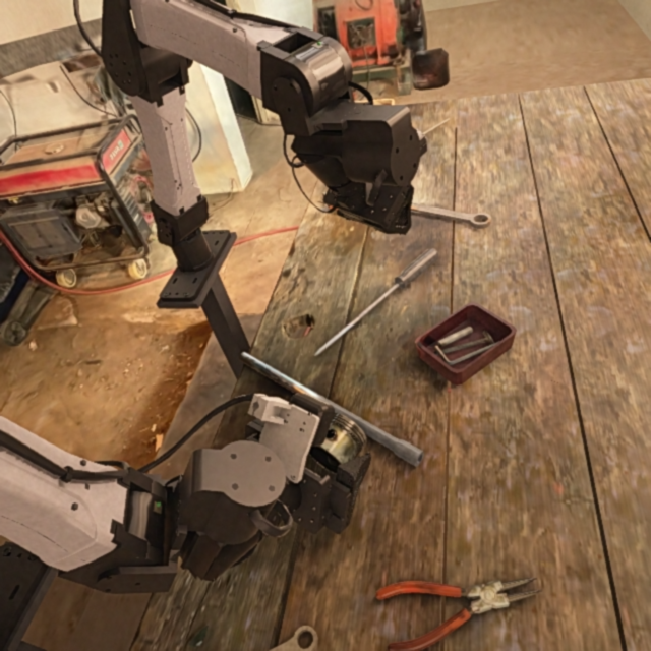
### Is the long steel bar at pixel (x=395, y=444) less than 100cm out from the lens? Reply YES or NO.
YES

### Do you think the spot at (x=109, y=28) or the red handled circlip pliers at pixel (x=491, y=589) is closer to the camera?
red handled circlip pliers at pixel (x=491, y=589)

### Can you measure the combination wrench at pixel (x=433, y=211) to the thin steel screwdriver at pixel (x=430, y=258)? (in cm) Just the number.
15.5

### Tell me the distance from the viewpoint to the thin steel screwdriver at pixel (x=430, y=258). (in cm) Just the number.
76.6

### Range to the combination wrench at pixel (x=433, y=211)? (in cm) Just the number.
87.8

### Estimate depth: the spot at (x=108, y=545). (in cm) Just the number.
33.9

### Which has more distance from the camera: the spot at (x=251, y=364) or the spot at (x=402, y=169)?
spot at (x=251, y=364)

